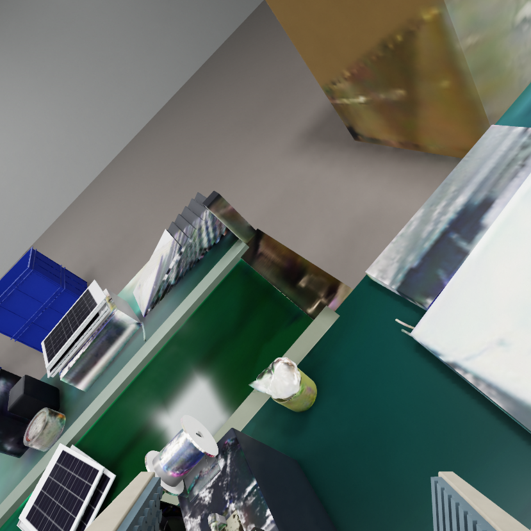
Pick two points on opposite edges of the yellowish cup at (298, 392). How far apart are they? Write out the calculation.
Actual size: about 6.6 cm
Edge pixels: (285, 406), (311, 379)
Apparent size = sqrt((311 - 285)^2 + (406 - 379)^2) = 37 px
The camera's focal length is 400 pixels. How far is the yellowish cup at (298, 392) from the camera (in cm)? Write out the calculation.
Distance from the camera = focal length * actual size / apparent size = 400 * 6.6 / 37 = 71.4 cm
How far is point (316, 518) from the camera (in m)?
0.533
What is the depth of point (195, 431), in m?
0.523
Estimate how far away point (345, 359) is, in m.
0.714
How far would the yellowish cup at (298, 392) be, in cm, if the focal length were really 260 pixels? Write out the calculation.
Distance from the camera = focal length * actual size / apparent size = 260 * 6.6 / 37 = 46.4 cm
